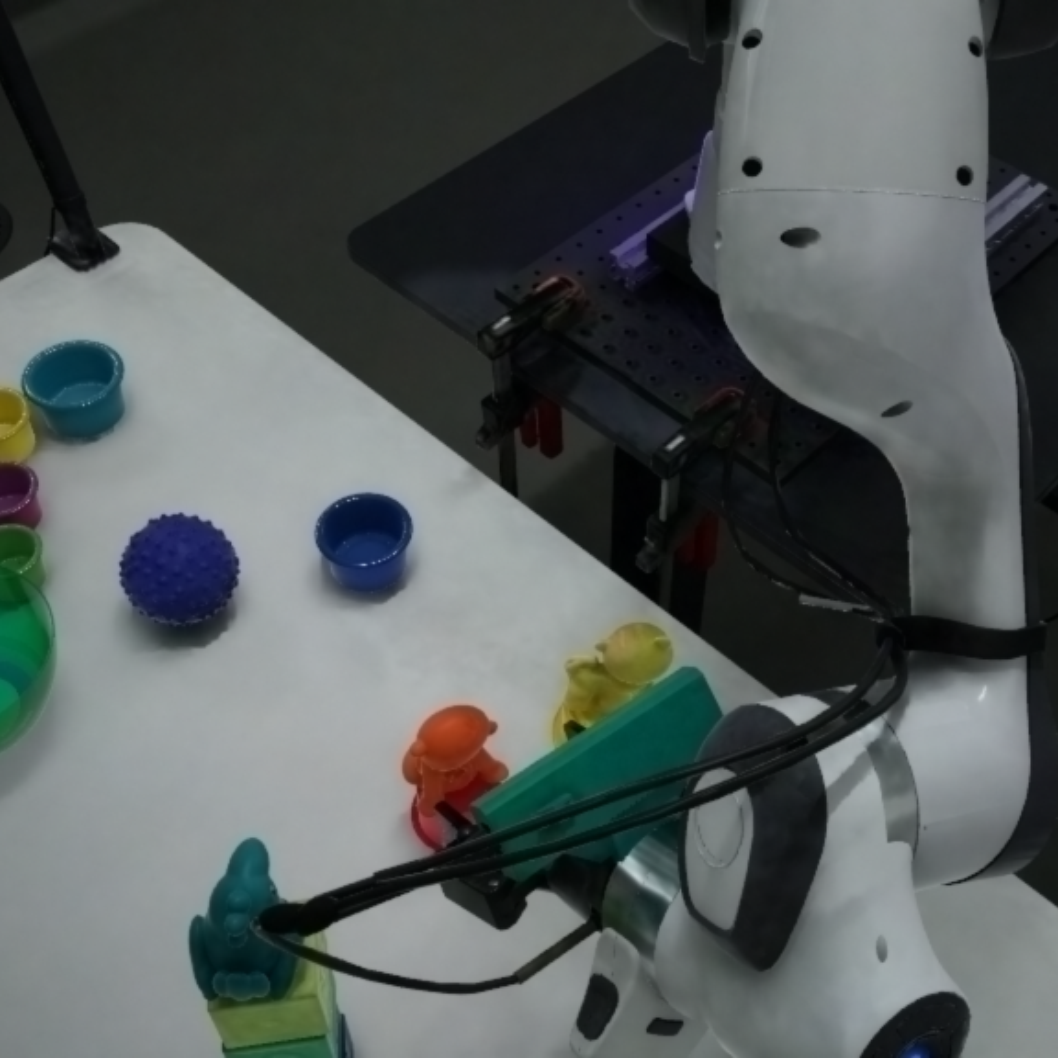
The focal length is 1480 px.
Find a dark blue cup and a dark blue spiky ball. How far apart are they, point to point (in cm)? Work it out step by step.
Dark blue cup: pixel (370, 562), depth ≈ 113.2 cm
Dark blue spiky ball: pixel (182, 551), depth ≈ 108.4 cm
Gap across the image ≈ 12.7 cm
Depth gap = 113.2 − 108.4 = 4.8 cm
Straight-line distance = √(gap across the image² + depth gap²) = √(12.7² + 4.8²) = 13.6 cm
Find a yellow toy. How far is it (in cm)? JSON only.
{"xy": [623, 680], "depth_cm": 102.0}
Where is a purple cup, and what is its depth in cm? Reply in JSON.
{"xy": [8, 485], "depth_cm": 119.5}
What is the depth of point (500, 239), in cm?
128.5
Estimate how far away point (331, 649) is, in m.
1.134
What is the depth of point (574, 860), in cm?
75.3
